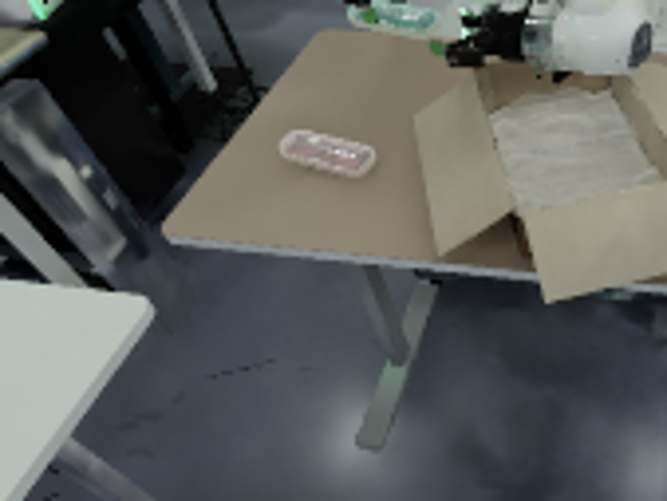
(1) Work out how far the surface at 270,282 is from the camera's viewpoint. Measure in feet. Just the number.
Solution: 7.4
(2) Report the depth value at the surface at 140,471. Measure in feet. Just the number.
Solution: 6.4
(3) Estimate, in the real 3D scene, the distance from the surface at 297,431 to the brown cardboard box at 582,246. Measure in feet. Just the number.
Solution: 4.1
